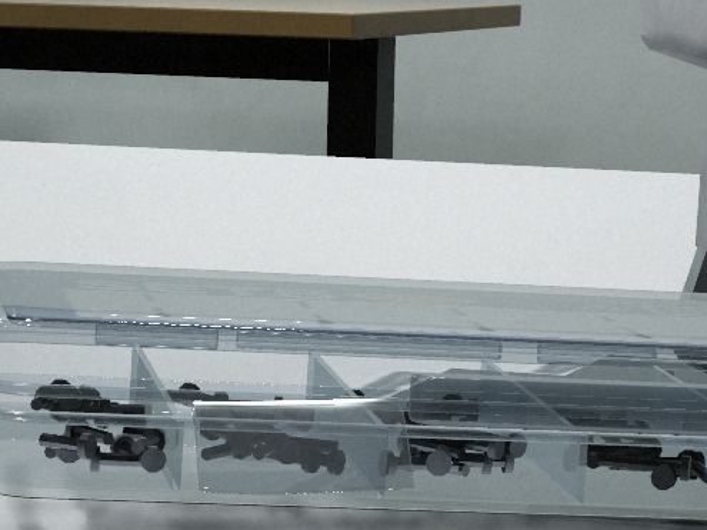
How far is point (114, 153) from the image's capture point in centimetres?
107.6

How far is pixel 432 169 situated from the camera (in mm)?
1039

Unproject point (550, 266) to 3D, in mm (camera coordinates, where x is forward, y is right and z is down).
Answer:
(739, 48, 0)

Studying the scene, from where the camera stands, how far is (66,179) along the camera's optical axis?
3.155 feet

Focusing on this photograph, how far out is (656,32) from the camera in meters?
0.507

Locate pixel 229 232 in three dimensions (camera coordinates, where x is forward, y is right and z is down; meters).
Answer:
(0.805, -0.033, -0.009)

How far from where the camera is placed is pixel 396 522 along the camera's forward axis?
1.352ft

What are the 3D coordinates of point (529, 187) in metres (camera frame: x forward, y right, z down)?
(0.971, 0.056, -0.024)

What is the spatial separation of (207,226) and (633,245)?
11.4cm

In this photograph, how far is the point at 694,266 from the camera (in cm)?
47.8

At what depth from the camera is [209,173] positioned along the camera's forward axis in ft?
3.273

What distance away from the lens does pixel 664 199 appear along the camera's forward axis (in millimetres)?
940

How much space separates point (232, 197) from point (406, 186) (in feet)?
0.254

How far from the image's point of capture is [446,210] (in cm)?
88.3
